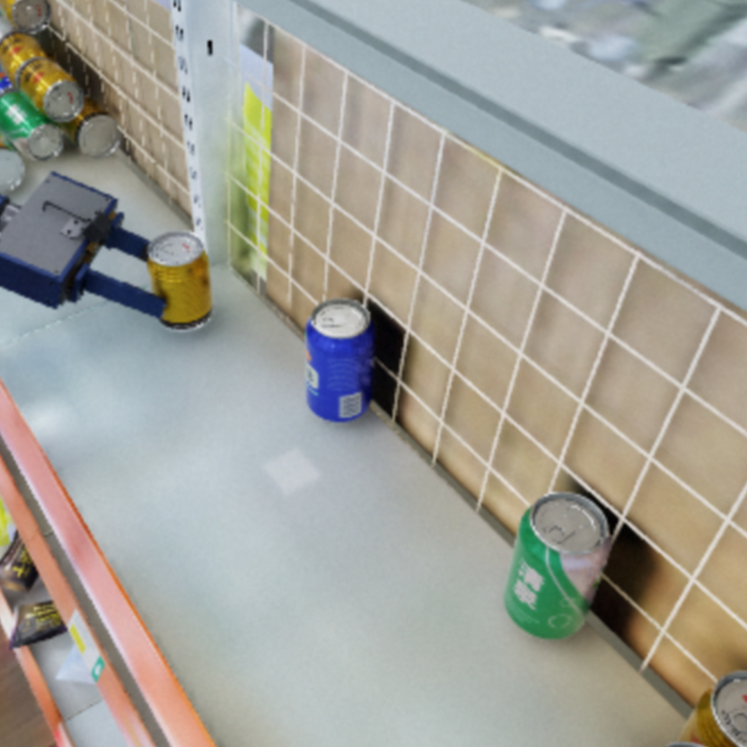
the gold can at (179, 260) - width (centimetres) = 6.1
real length of the gold can at (179, 260) (centimetres) = 10.9
the standing green can at (563, 556)/the gold can at (179, 260) closer to camera = standing green can
